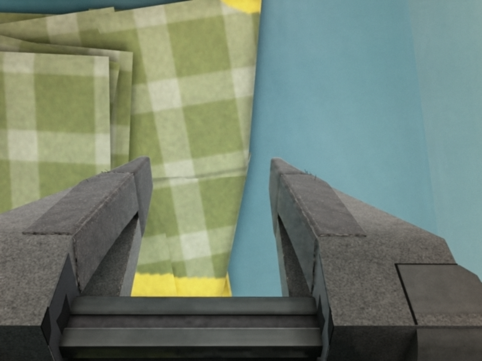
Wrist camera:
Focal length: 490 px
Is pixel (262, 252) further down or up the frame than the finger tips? Pixel (262, 252) is further down in the frame.
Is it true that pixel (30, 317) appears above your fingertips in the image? No.
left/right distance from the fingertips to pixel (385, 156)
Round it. 0.09 meters to the right, more or less.
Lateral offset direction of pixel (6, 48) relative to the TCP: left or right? From what I can see, left.
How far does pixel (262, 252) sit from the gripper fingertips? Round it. Estimated at 0.12 meters.
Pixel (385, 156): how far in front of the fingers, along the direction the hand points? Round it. Looks like 0.07 meters.
